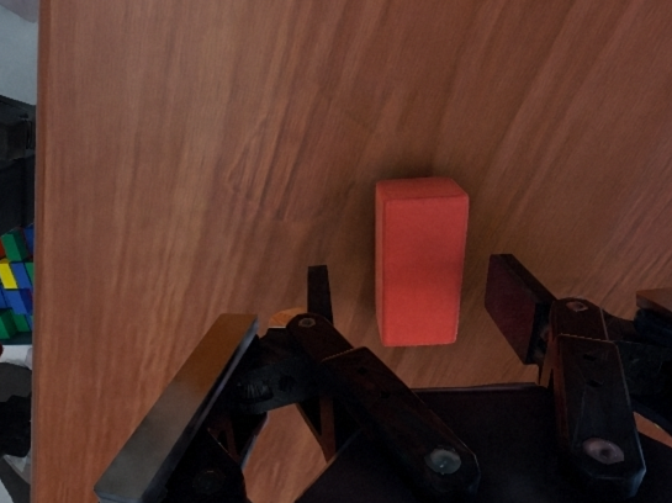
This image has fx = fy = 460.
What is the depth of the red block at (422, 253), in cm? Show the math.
Physical size ≈ 6.4 cm
Edges: (422, 177), (422, 345)
Apparent size = 345 − 177 = 168 px
Depth = focal length × physical size / apparent size = 460 × 6.4 / 168 = 17.5 cm
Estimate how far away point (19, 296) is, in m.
1.011
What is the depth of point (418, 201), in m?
0.156
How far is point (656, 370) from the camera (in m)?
0.119
